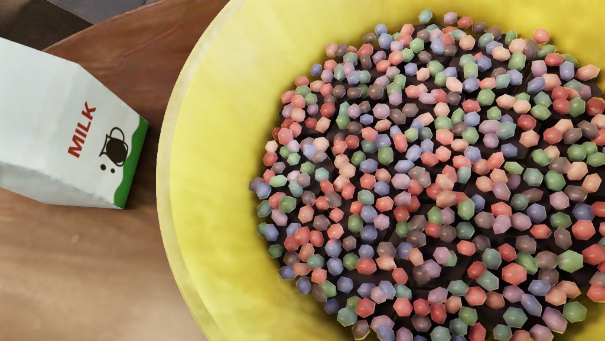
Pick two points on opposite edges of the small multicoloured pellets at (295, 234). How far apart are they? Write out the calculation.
Real size: about 2.3 cm
Edges: (276, 257), (317, 209)
Size in pixels = sqrt((317 - 276)^2 + (257 - 209)^2) = 63 px
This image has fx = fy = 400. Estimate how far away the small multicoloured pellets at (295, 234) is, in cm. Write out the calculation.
Distance = focal length * real size / size in pixels = 400 * 2.3 / 63 = 14.6 cm
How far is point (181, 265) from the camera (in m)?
0.117
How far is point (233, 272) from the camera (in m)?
0.132
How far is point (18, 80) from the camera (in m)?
0.165
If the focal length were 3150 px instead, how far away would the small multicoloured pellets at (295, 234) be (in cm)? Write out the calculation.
Distance = focal length * real size / size in pixels = 3150 * 2.3 / 63 = 115.0 cm
